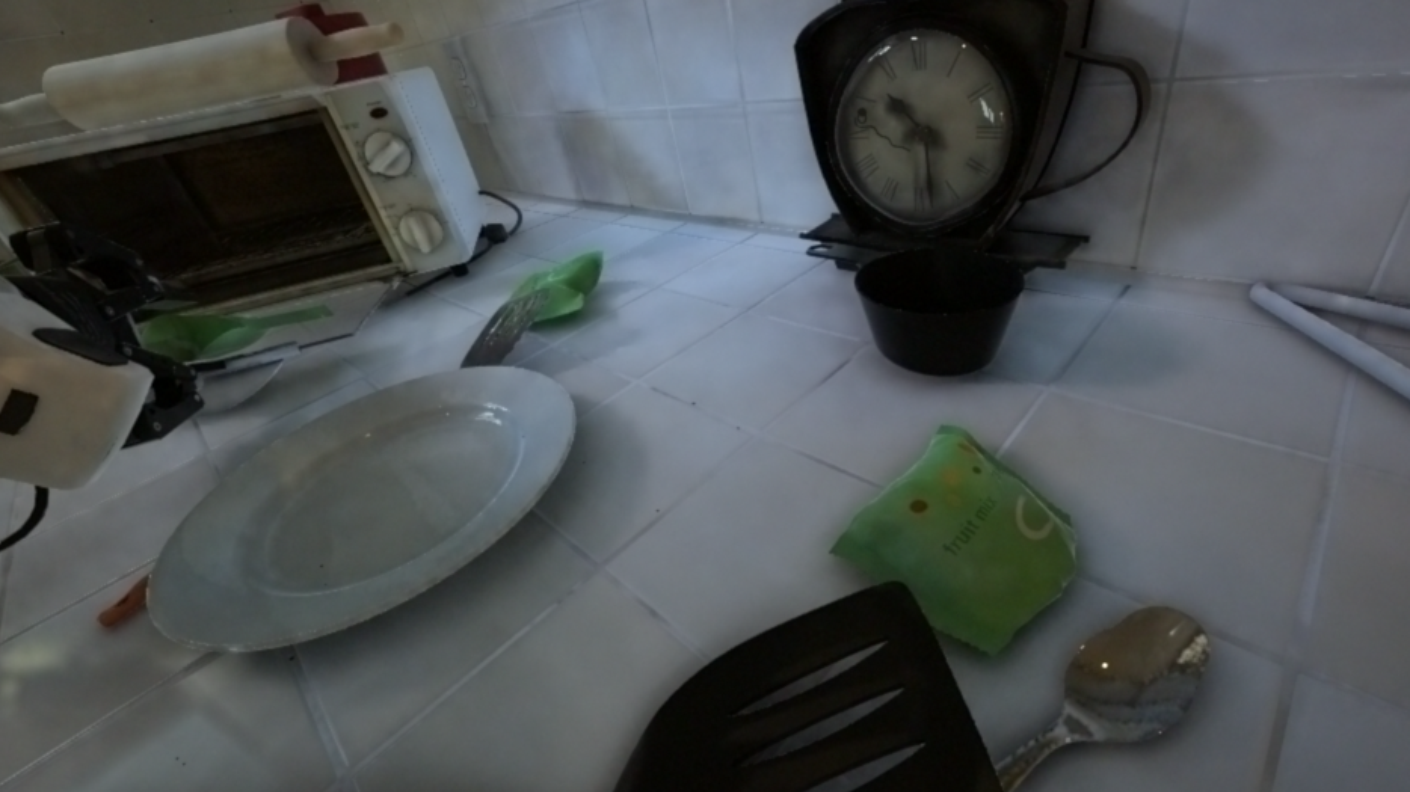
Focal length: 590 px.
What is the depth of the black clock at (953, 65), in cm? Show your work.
Real span: about 20.9 cm
Endpoints: (797, 70), (1133, 60)
Span in the image = sqrt((1133 - 797)^2 + (70 - 60)^2) = 336 px
Distance from the camera = focal length * real span / span in the image = 590 * 20.9 / 336 = 36.7 cm
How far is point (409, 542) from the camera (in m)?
0.293
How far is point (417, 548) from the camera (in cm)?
28.8
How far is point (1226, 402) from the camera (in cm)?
28.8
